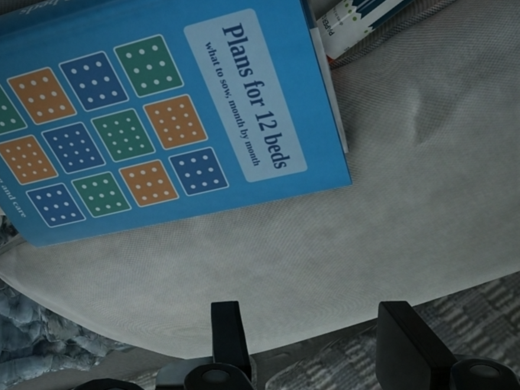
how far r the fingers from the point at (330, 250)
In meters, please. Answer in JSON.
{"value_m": 0.330}
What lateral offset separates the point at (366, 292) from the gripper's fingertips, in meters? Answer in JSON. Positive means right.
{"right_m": 0.116}
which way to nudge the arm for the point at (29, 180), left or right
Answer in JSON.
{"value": "left"}
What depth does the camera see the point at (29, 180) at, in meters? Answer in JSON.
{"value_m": 0.430}
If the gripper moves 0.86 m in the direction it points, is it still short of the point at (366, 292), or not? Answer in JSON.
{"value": false}
